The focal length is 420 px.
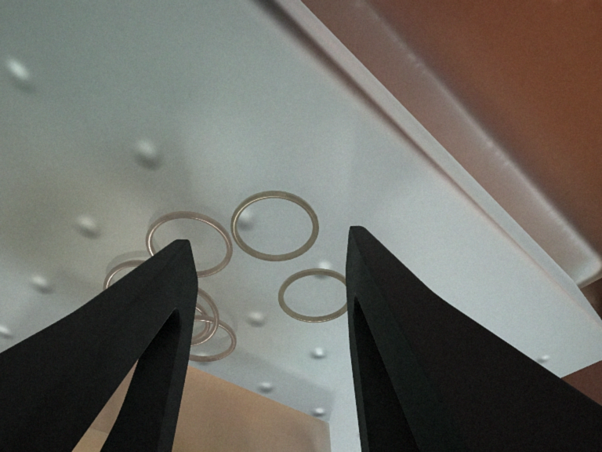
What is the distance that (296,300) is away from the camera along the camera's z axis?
0.11m

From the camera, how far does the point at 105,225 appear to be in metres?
0.10

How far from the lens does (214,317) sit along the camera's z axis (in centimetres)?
10.8

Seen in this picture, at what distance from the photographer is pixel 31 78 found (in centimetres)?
7.6

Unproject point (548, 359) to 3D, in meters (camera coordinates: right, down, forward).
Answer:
(0.078, 0.042, 0.134)

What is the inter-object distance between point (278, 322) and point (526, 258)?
0.220 ft

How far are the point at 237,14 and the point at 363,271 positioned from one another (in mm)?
47

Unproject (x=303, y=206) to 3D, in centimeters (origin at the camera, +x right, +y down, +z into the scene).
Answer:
(0.1, -0.4, 9.1)

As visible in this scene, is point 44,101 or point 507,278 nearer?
point 44,101

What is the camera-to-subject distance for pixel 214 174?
3.49 inches

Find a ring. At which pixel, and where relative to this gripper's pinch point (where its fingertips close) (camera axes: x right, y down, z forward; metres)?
(306, 246), offset (0.008, -0.002, 0.005)

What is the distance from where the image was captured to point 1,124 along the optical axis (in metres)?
0.08

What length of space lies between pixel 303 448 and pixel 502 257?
0.09 m

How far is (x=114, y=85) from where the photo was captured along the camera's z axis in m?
0.08

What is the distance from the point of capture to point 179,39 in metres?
0.07

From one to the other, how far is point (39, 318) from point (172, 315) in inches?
2.28
